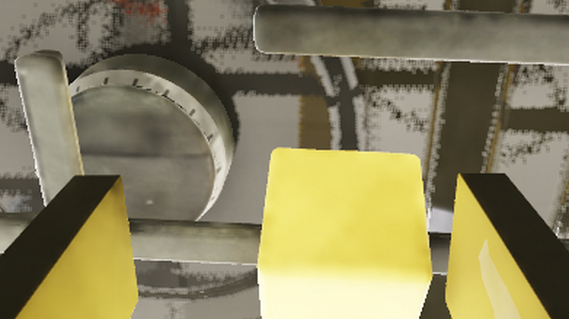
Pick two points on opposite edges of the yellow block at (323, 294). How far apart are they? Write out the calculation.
Real span ~ 2.6 cm
Edge pixels: (259, 292), (424, 298)
Span in pixels = sqrt((424 - 259)**2 + (298 - 292)**2) = 165 px
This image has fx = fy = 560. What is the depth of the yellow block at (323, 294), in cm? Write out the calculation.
Distance from the camera = focal length * real span / span in pixels = 560 * 2.6 / 165 = 8.8 cm
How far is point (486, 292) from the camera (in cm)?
6.9
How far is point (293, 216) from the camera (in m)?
0.091
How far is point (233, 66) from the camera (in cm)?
17.0
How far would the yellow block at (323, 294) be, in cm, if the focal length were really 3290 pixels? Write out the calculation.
Distance from the camera = focal length * real span / span in pixels = 3290 * 2.6 / 165 = 51.8 cm
